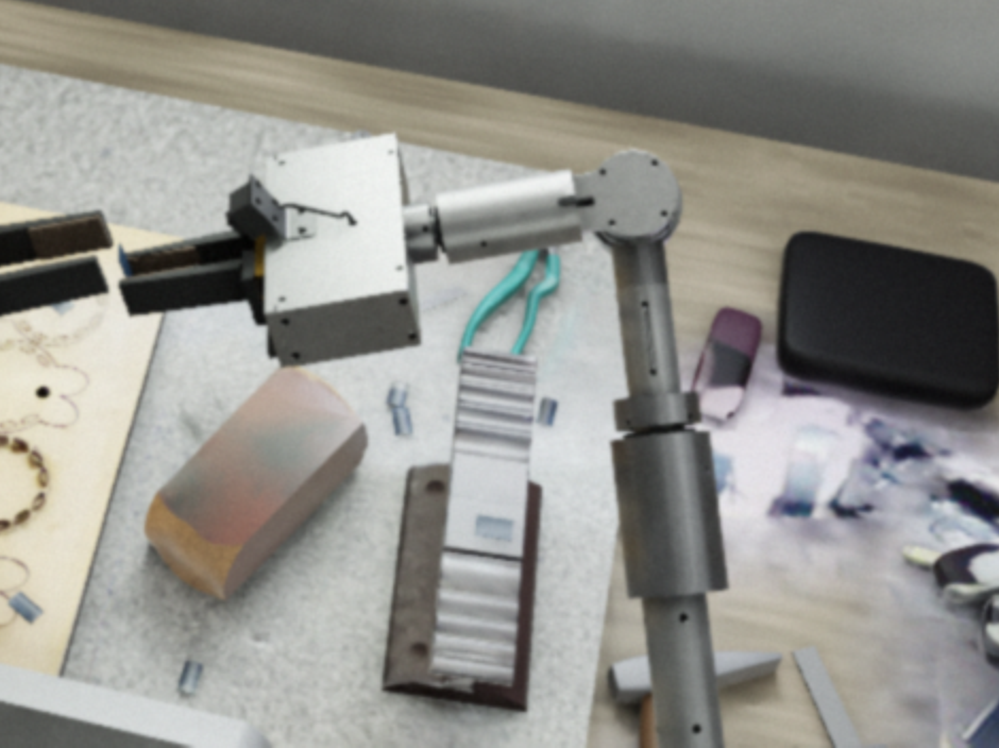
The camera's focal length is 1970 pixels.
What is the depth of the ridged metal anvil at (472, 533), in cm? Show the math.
Physical size ≈ 24.6 cm
Endpoints: (453, 701), (495, 350)
Size in pixels = √((495 - 453)² + (701 - 350)²) = 354 px
Depth = focal length · physical size / size in pixels = 1970 · 24.6 / 354 = 136.9 cm
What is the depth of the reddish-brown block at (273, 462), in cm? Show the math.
Physical size ≈ 17.3 cm
Endpoints: (170, 569), (339, 394)
Size in pixels = √((339 - 170)² + (569 - 394)²) = 243 px
Depth = focal length · physical size / size in pixels = 1970 · 17.3 / 243 = 140.3 cm
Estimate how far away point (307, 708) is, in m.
1.35
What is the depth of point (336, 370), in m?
1.53
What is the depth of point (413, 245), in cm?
115.5
